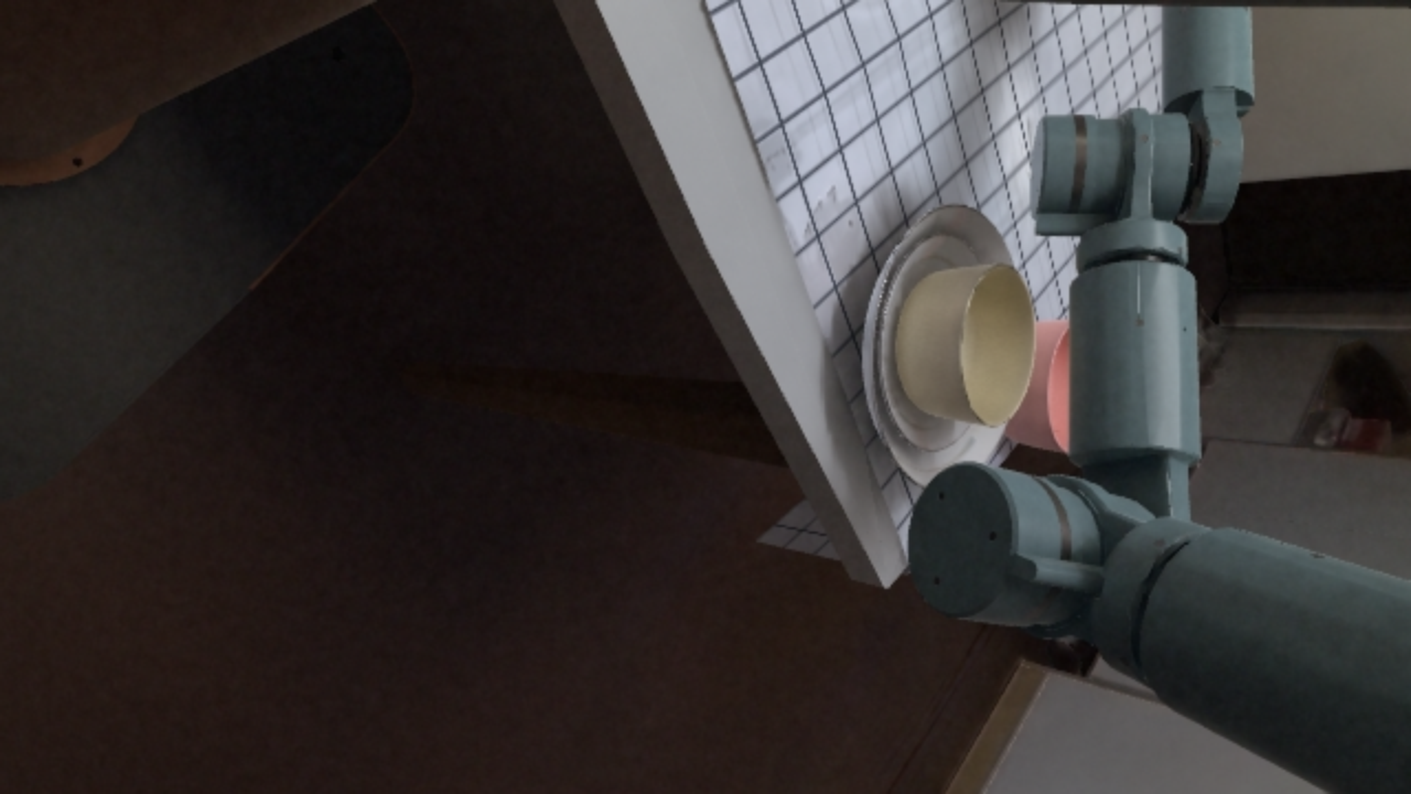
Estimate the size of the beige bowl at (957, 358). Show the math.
Physical size ≈ 10.2 cm
Opposite edges: (965, 267), (965, 422)
Size in the image = 422 - 267 = 155 px
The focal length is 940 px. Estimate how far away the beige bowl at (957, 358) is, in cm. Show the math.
Depth = focal length × physical size / size in the image = 940 × 10.2 / 155 = 61.9 cm
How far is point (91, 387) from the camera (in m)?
0.709
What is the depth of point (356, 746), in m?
1.162
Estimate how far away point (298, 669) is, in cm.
110.4
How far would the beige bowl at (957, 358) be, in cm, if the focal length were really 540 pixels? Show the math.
Depth = focal length × physical size / size in the image = 540 × 10.2 / 155 = 35.5 cm
